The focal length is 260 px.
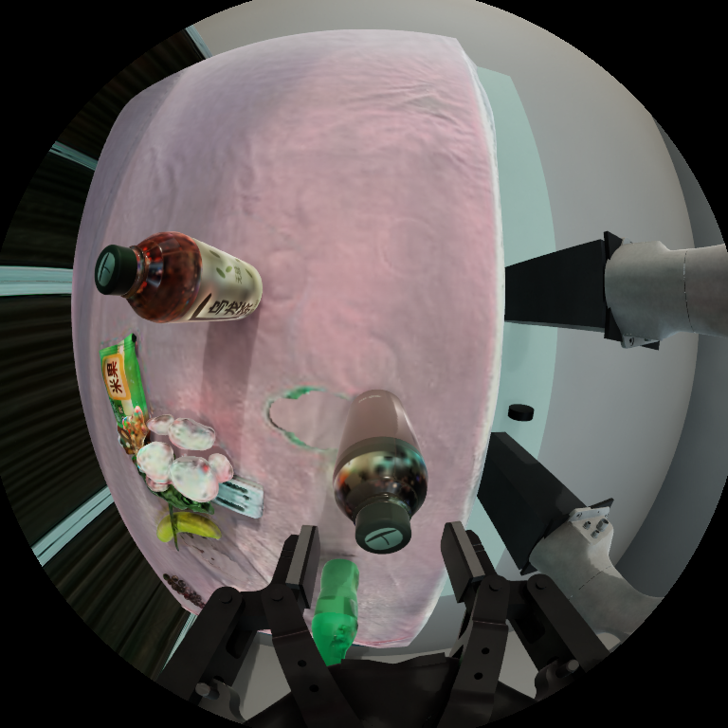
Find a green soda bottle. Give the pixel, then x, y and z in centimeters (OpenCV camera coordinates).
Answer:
(333,611), at (-4.0, 32.5, 23.3)

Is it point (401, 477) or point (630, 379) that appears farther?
point (630, 379)

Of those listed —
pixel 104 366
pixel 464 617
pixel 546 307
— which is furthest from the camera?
pixel 546 307

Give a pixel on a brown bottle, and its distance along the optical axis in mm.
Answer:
(382,456), 143 mm

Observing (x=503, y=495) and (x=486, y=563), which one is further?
(x=503, y=495)

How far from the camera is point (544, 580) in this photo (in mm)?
57

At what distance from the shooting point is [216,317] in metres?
0.203

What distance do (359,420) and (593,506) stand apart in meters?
0.552

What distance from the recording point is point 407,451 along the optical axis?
15.2 cm

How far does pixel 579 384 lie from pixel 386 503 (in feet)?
4.713

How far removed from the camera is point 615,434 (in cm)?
109.7

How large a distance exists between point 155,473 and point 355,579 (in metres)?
0.318

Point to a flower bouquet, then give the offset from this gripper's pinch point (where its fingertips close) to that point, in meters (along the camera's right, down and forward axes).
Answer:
(163, 472), offset (-0.243, 0.041, 0.118)

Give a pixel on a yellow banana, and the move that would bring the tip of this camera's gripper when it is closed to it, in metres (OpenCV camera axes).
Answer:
(199, 521), offset (-0.275, 0.170, 0.205)

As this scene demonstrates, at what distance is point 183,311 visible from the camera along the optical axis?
0.147 meters

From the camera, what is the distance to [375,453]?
14.6cm

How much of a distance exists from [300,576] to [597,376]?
1611 mm

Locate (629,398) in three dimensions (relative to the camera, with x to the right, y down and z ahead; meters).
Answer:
(1.712, 0.223, 1.055)

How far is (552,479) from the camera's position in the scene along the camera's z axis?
0.482 metres

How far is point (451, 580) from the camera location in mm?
86

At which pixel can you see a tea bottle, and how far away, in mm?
[181,262], 127 mm

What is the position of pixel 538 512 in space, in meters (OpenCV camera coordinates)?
(0.345, 0.293, 0.379)
